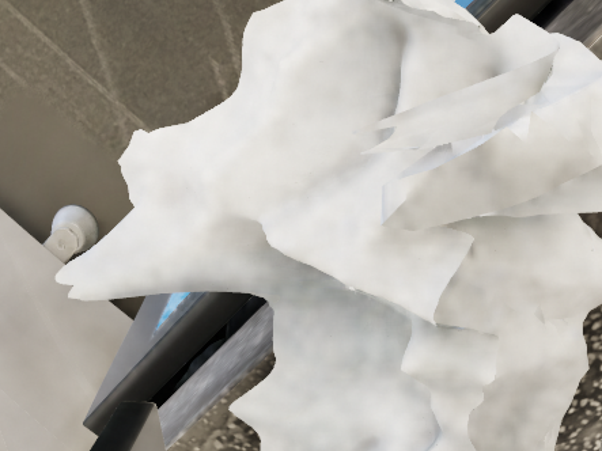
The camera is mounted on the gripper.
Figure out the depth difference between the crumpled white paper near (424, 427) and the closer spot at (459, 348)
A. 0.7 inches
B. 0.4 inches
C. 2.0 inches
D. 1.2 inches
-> D. 1.2 inches
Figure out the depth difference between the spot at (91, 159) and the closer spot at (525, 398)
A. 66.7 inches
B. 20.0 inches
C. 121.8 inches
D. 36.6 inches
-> D. 36.6 inches
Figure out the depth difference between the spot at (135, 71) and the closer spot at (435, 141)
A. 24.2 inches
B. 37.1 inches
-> B. 37.1 inches
